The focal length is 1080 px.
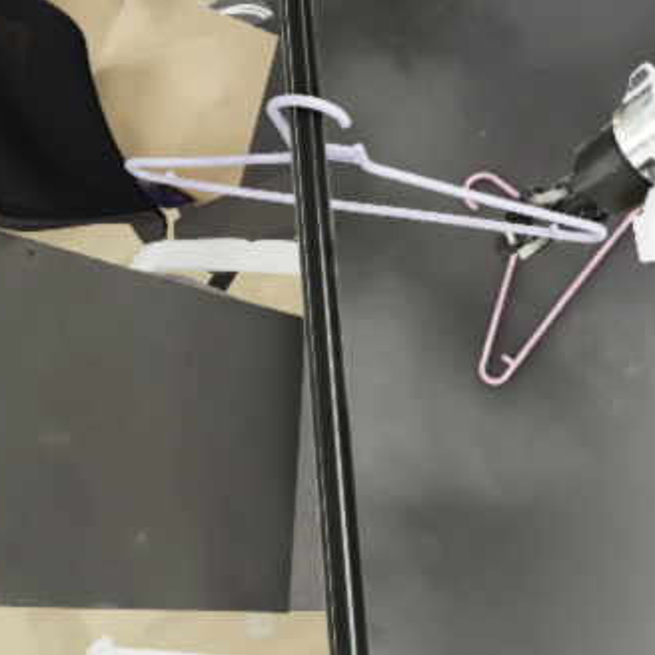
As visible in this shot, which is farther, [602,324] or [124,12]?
[124,12]

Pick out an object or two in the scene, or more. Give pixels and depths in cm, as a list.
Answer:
- purple hanger [352,154]: 73.1 cm
- dark grey square board [96,472]: 141.8 cm

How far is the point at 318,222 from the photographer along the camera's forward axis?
2.118 ft

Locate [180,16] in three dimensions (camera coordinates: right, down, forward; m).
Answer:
(-0.250, -0.527, 1.794)

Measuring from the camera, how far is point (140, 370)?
4.881ft

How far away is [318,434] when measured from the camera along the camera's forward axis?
61.4 centimetres

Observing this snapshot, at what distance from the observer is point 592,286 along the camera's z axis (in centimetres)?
136.3

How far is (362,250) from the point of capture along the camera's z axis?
1434mm

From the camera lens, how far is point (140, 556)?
1.453 metres

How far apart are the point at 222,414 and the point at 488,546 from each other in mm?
453

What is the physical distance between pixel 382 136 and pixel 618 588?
642mm

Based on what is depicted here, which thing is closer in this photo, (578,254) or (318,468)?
(318,468)

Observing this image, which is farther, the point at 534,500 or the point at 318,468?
the point at 534,500

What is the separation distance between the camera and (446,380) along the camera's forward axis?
4.506 ft

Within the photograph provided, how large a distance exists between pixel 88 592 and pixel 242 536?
263mm

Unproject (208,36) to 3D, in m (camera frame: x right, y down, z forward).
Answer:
(-0.202, -0.491, 1.790)

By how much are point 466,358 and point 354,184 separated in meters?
0.282

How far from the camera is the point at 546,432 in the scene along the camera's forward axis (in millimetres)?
1335
